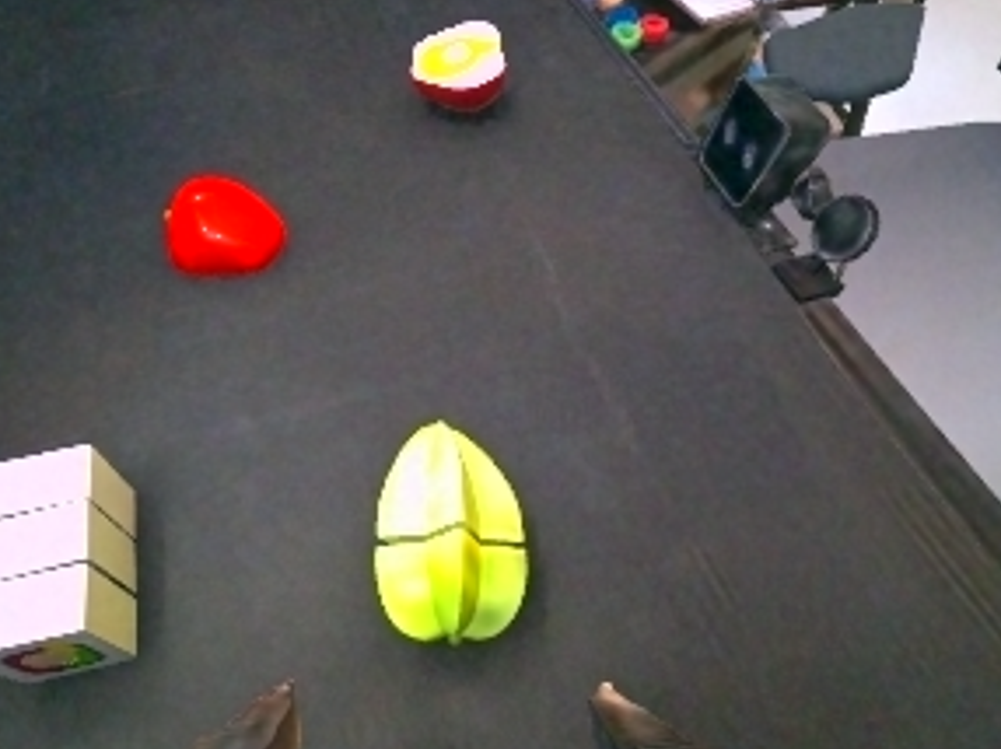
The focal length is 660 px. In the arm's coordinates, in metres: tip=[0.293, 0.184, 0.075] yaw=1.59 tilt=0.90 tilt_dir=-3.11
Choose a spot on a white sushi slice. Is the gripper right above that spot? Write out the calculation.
White sushi slice: pixel (92, 533)
Where the gripper would land: (447, 736)
Error right in the image ≈ -0.115 m
Error up in the image ≈ 0.058 m
Image right, in the arm's axes = (cos(yaw), sin(yaw)) = (cos(1.59), sin(1.59)) = (-0.019, 1.000)
Image up, in the arm's axes = (-sin(yaw), cos(yaw)) = (-1.000, -0.019)
Move = error right * image right + error up * image up = -0.115 * (-0.019, 1.000) + 0.058 * (-1.000, -0.019) = (-0.056, -0.116) m
Goal = tip + move = (0.293, 0.184) + (-0.056, -0.116) = (0.237, 0.068) m
Length of the move = sqrt((-0.056)^2 + (-0.116)^2) = 0.129 m
Lined up (within 0.02 m)? 0.129 >= 0.02, so no
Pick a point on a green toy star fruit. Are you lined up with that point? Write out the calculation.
Green toy star fruit: pixel (439, 589)
Where the gripper would land: (447, 736)
Error right in the image ≈ -0.002 m
Error up in the image ≈ 0.038 m
Image right, in the arm's axes = (cos(yaw), sin(yaw)) = (cos(1.59), sin(1.59)) = (-0.019, 1.000)
Image up, in the arm's axes = (-sin(yaw), cos(yaw)) = (-1.000, -0.019)
Move = error right * image right + error up * image up = -0.002 * (-0.019, 1.000) + 0.038 * (-1.000, -0.019) = (-0.038, -0.003) m
Goal = tip + move = (0.293, 0.184) + (-0.038, -0.003) = (0.255, 0.181) m
Length of the move = sqrt((-0.038)^2 + (-0.003)^2) = 0.038 m
Lined up (within 0.02 m)? 0.038 >= 0.02, so no
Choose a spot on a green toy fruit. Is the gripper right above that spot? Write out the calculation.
Green toy fruit: pixel (439, 484)
Where the gripper would land: (447, 736)
Error right in the image ≈ -0.002 m
Error up in the image ≈ 0.073 m
Image right, in the arm's axes = (cos(yaw), sin(yaw)) = (cos(1.59), sin(1.59)) = (-0.019, 1.000)
Image up, in the arm's axes = (-sin(yaw), cos(yaw)) = (-1.000, -0.019)
Move = error right * image right + error up * image up = -0.002 * (-0.019, 1.000) + 0.073 * (-1.000, -0.019) = (-0.073, -0.003) m
Goal = tip + move = (0.293, 0.184) + (-0.073, -0.003) = (0.220, 0.181) m
Length of the move = sqrt((-0.073)^2 + (-0.003)^2) = 0.073 m
Lined up (within 0.02 m)? 0.073 >= 0.02, so no
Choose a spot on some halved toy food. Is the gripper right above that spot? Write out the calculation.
Halved toy food: pixel (442, 57)
Where the gripper would land: (447, 736)
Error right in the image ≈ -0.001 m
Error up in the image ≈ 0.341 m
Image right, in the arm's axes = (cos(yaw), sin(yaw)) = (cos(1.59), sin(1.59)) = (-0.019, 1.000)
Image up, in the arm's axes = (-sin(yaw), cos(yaw)) = (-1.000, -0.019)
Move = error right * image right + error up * image up = -0.001 * (-0.019, 1.000) + 0.341 * (-1.000, -0.019) = (-0.341, -0.007) m
Goal = tip + move = (0.293, 0.184) + (-0.341, -0.007) = (-0.048, 0.177) m
Length of the move = sqrt((-0.341)^2 + (-0.007)^2) = 0.341 m
Lined up (within 0.02 m)? 0.341 >= 0.02, so no
